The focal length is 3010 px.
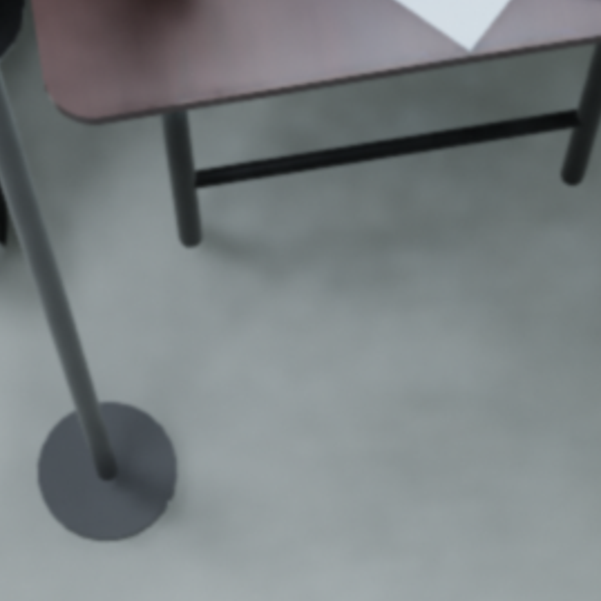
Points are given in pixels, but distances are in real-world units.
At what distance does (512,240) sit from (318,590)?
414 mm

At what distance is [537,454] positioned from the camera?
303.7 cm

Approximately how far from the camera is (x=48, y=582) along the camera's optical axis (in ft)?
9.86

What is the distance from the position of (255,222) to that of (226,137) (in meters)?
0.10

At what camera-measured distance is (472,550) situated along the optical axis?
9.881ft

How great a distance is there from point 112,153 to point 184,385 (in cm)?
25.9

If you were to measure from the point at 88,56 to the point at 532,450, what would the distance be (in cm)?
85.5

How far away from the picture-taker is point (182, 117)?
2.69 m

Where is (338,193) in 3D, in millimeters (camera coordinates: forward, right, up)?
(3108, 39, 111)

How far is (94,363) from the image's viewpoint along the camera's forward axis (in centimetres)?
306.2

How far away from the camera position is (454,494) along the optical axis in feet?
9.93

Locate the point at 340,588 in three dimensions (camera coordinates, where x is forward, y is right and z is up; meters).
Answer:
(3.002, 0.040, -0.286)

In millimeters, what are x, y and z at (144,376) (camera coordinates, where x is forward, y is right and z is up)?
(3058, -158, -77)

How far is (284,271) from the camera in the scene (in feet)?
10.13

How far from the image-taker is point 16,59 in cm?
314.6

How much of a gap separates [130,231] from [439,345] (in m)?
0.34

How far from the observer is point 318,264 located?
308.8 cm
